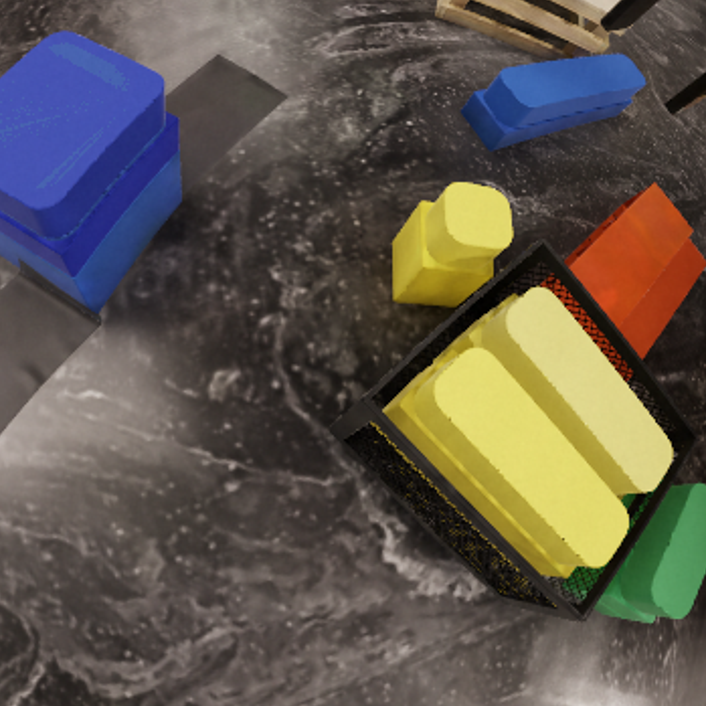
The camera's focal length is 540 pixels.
Which one's nearer, the black mesh basket near x=557, y=601 or the surface at x=348, y=181? The black mesh basket near x=557, y=601
Find the distance between the surface at x=348, y=181 and the black mesh basket near x=557, y=601. About 20.7 cm
What's the z-distance of the surface at x=444, y=17 from the camera? About 30.7 cm
Who's closer to the camera, the surface at x=543, y=346 or the surface at x=363, y=276? The surface at x=543, y=346
Between the surface at x=363, y=276 and the surface at x=284, y=87, how far is it? About 11.6 cm
how far is it the surface at x=444, y=17 to the surface at x=543, y=346 About 24.9 cm
Say the depth of the surface at x=284, y=87. About 26.5 cm
The surface at x=187, y=156 further away than the surface at x=13, y=138? Yes
